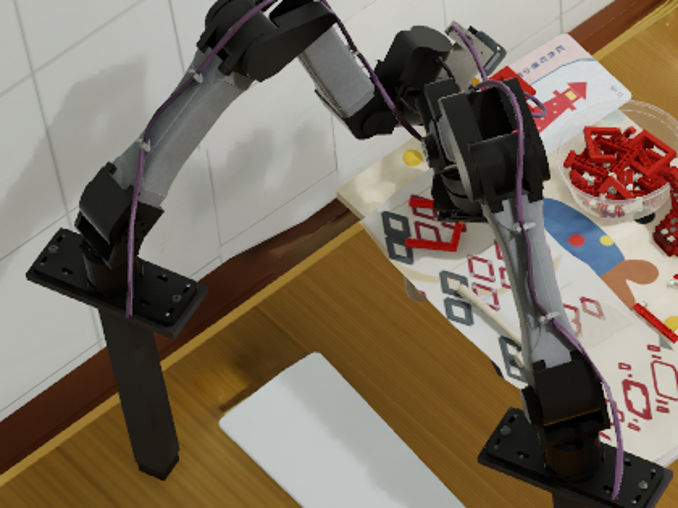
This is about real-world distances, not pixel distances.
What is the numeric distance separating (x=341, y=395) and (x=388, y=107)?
0.461 meters

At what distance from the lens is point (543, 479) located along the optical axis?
4.119 metres

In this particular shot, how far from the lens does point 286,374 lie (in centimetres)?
472.1

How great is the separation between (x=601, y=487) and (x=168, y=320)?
0.572 m

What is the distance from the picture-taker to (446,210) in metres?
4.408

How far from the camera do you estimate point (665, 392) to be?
4.325m

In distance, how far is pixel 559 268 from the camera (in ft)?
14.624

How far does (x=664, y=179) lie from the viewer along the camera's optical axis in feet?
14.760

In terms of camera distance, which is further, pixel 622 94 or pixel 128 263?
pixel 622 94

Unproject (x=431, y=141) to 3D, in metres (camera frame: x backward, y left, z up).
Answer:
(-4.246, -0.108, 0.132)

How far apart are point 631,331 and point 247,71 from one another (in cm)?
58.5

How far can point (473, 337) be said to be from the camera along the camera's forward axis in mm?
4404

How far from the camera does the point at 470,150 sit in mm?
3998

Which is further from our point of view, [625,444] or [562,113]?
[562,113]

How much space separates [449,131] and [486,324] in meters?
0.449

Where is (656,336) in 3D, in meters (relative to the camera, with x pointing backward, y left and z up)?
(-4.377, -0.382, -0.099)
